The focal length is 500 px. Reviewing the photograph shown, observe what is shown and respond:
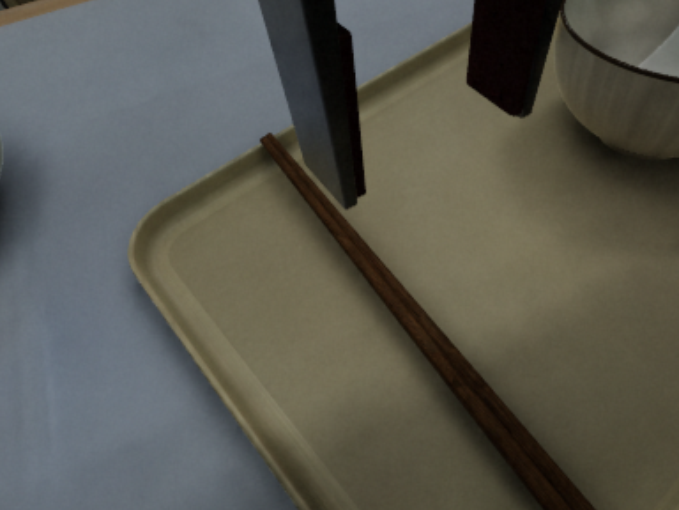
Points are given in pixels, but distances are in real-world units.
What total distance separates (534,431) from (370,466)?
0.063 m

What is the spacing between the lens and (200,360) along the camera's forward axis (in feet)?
0.679

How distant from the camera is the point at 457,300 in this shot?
22.5 centimetres

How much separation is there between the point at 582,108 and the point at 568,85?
13 millimetres

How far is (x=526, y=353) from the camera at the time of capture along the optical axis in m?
0.206

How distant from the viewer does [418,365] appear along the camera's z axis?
0.207 metres

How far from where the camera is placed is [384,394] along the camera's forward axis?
0.201m

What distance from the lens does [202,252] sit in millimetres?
259

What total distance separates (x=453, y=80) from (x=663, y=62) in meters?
0.117

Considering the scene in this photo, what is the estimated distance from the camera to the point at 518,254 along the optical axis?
23.7 cm

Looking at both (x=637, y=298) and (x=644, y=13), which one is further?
(x=644, y=13)

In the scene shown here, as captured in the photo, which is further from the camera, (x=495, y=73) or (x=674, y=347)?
(x=674, y=347)

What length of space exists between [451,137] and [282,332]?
0.155m

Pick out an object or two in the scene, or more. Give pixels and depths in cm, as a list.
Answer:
- brown wooden chopstick [563, 486]: 16.6 cm

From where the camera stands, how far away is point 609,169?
0.870 feet

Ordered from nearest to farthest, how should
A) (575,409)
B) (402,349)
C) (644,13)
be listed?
(575,409), (402,349), (644,13)

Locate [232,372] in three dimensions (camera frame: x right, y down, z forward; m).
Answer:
(-0.046, 0.051, 0.214)

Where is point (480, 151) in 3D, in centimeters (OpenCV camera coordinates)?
(8.0, -5.8, 28.4)
